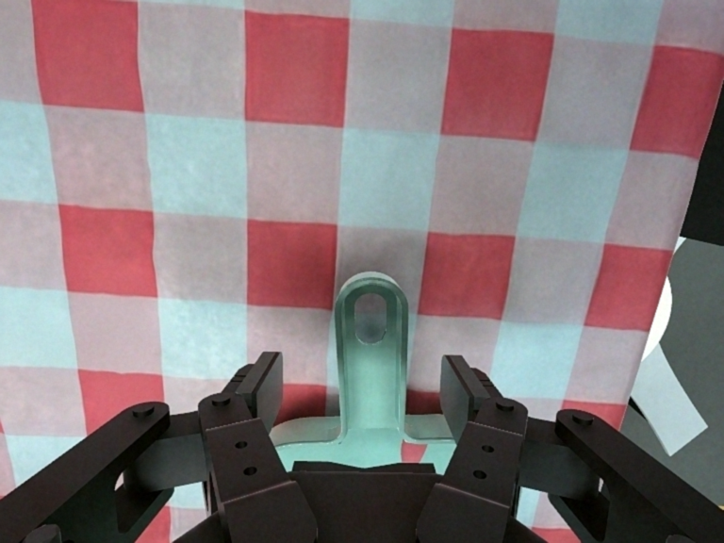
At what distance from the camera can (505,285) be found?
182 millimetres

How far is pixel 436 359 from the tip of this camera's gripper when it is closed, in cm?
5.4

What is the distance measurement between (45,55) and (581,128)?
0.706 ft

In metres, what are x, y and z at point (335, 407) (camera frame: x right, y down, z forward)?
(-0.014, 0.069, 0.198)

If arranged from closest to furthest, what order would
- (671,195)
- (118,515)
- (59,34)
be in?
(118,515), (59,34), (671,195)

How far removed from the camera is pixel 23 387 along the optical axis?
194 mm

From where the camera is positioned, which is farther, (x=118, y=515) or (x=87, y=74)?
(x=87, y=74)

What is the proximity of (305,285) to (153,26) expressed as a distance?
11.8cm

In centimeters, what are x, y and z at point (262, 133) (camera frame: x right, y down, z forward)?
(-4.1, -5.7, 16.3)

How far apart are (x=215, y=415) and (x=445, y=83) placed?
14.6 cm

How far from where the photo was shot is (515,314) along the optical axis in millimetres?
183

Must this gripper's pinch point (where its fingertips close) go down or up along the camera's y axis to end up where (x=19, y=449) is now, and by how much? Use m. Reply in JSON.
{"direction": "down", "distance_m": 0.051}

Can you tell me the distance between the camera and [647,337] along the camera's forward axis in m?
0.191

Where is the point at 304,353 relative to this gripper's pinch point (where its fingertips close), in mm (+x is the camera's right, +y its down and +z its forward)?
(-28, -2, 38)

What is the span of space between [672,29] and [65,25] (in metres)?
0.238

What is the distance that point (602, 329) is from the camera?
188mm

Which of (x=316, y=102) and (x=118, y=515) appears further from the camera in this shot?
(x=316, y=102)

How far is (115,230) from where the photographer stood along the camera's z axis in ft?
0.573

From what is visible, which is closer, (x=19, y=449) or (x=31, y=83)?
(x=31, y=83)

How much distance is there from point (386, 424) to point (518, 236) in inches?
4.09

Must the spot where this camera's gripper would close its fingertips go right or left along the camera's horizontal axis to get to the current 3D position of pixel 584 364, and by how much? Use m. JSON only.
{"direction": "right", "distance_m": 0.110}

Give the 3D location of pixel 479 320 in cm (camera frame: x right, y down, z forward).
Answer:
(5.6, 2.3, 18.7)

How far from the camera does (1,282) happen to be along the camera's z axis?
0.590ft

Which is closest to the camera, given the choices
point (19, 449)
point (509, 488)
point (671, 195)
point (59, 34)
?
point (509, 488)

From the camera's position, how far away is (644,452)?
8.9cm

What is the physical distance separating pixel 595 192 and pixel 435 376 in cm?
11.1

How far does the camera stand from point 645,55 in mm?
158
